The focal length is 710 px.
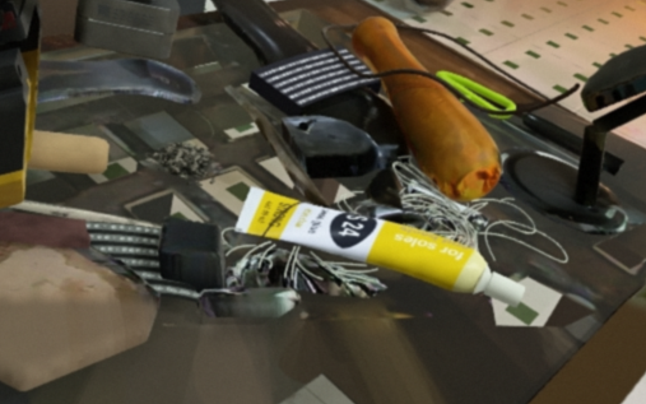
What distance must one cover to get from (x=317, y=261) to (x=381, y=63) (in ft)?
0.83

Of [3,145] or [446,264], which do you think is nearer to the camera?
[3,145]

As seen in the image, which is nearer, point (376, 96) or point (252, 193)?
point (252, 193)

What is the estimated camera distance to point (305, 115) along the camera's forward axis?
0.54 meters

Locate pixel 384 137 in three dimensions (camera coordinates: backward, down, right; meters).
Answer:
(-0.537, -0.049, 0.046)

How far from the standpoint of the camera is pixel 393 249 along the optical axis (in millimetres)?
407

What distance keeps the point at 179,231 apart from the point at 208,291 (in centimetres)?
3.5

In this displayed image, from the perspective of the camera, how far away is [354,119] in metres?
0.55

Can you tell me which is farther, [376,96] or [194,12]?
[194,12]

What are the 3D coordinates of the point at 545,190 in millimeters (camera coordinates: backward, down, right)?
(-538, -9, 164)

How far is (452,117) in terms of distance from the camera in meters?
0.51

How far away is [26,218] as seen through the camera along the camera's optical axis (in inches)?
14.47

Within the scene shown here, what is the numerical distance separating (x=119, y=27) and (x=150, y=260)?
13.2 centimetres

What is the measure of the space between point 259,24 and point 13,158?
0.36 metres

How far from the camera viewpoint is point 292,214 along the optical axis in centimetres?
42.4

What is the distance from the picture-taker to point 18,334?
306mm

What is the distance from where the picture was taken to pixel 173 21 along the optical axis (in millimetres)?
297
